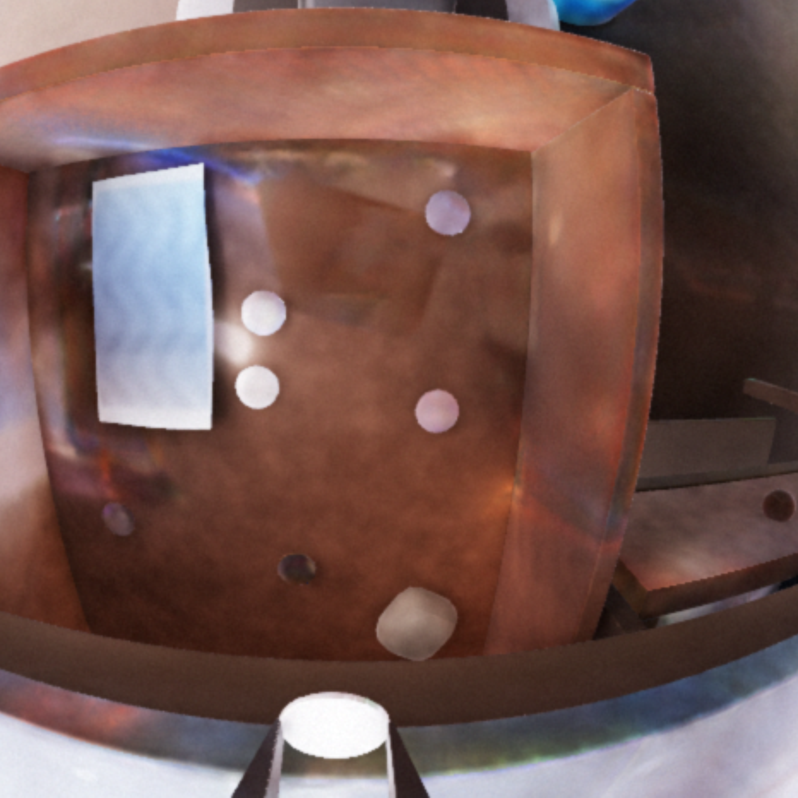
Prompt: Is the gripper more to the left than the pale blue rectangular sheet is? Yes or no?
Response: No.

Prompt: Would the gripper still be short of the pale blue rectangular sheet after advancing 7 cm in the direction it points? Yes or no?
Response: Yes.

